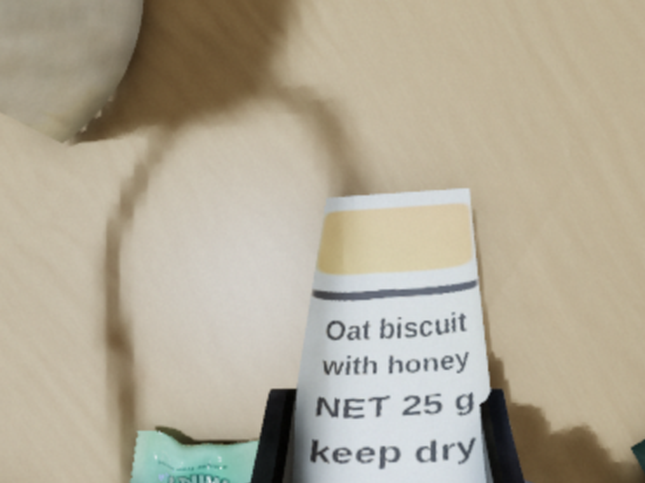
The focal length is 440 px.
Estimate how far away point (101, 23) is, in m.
0.156
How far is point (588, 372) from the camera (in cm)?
18.1
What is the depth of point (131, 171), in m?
0.177
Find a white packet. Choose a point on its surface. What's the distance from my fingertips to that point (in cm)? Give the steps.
Where the fingertips would meet: at (386, 406), depth ~ 12.3 cm
White packet: at (414, 333), depth ~ 11.7 cm
Ahead = object depth - fingertip depth = 11.7 - 12.3 = -0.6 cm
Right of the fingertips ~ 0.7 cm
Down from the fingertips ~ -2.0 cm
Distance = sqrt(ahead**2 + right**2 + down**2) = sqrt((-0.6)**2 + 0.7**2 + (-2.0)**2) = 2.2 cm
